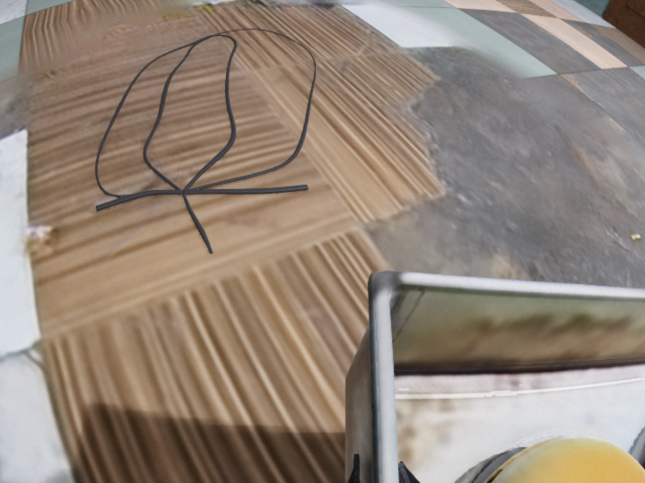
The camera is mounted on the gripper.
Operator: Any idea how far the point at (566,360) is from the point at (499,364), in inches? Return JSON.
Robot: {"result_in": 1.5}
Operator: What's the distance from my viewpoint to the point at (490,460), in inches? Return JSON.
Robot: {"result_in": 5.4}
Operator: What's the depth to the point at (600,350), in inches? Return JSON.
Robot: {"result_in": 6.0}
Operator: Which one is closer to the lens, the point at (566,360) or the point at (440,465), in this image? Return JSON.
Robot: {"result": "point at (440,465)"}
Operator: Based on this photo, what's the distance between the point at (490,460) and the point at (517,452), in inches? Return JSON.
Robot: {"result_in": 0.6}
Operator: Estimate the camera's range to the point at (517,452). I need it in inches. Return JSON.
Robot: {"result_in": 5.5}
